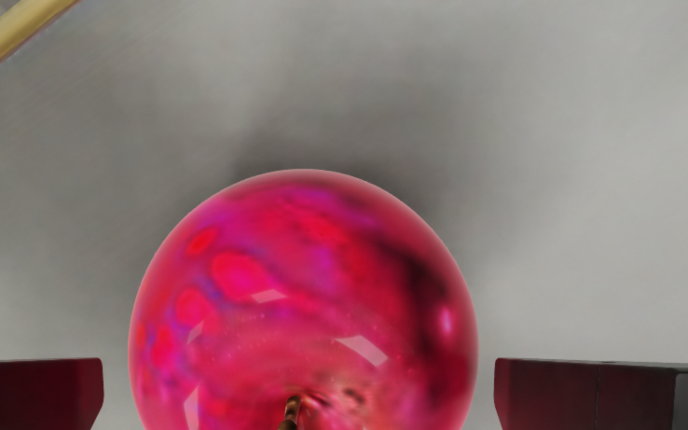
[request] What distance separates the spot at column 657, row 150 from the camera (cm)? A rough figure will do.
[reply] 20
[request] What distance separates the spot at column 64, row 170 from the camera (cm)? A rough figure will do.
[reply] 21
[request] What distance separates the spot at column 488, row 154 from the camera (cm)? A rough figure will do.
[reply] 20
[request] What distance separates the spot at column 278, row 131 from the camera (cm)? A rough figure will do.
[reply] 20
[request] What distance separates the spot at column 502, row 193 from the camera (cm)? A rough figure will do.
[reply] 21
[request] What distance separates the spot at column 418, row 410 from the camera (cm)? A rough figure will do.
[reply] 15
[request] Please give distance of the spot at column 158, row 117 from the spot at column 64, row 170. (in cm) A rough figure will do.
[reply] 3
